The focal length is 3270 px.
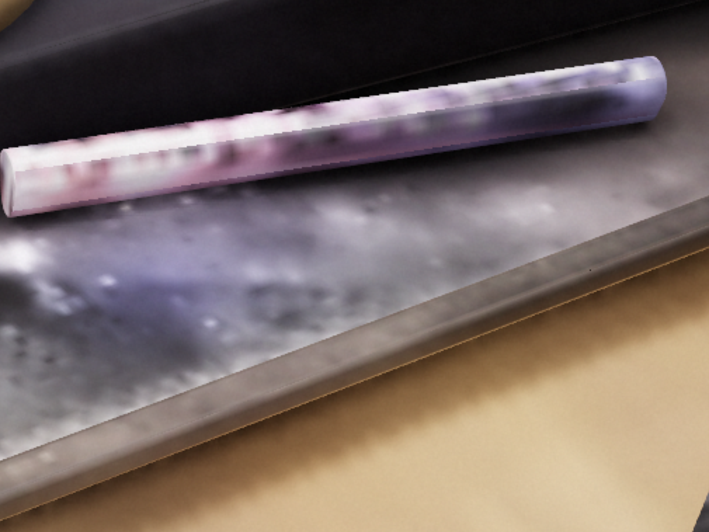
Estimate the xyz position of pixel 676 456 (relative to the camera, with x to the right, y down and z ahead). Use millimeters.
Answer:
(50, 30, 512)

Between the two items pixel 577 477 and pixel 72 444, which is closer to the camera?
pixel 72 444

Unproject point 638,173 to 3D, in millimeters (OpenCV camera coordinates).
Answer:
(49, -16, 566)

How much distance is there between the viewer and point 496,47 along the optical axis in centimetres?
58.5

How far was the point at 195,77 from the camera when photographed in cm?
55.1

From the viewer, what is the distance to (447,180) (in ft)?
1.83

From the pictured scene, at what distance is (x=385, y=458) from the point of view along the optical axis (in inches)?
19.87

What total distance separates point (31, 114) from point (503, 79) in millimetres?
83

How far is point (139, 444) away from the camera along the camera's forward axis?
0.47 meters

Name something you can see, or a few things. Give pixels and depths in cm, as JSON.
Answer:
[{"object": "slim mottled rod", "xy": [529, 97], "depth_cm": 56.0}]

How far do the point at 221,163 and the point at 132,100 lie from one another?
1.9 cm

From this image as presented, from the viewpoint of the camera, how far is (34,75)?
1.744ft

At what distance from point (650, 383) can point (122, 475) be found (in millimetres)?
89

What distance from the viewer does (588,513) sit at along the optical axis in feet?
1.64

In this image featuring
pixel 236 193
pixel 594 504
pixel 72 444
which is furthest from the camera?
pixel 236 193

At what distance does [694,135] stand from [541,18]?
3.5 cm

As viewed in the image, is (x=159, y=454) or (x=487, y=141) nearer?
(x=159, y=454)

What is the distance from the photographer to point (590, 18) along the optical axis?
594 millimetres
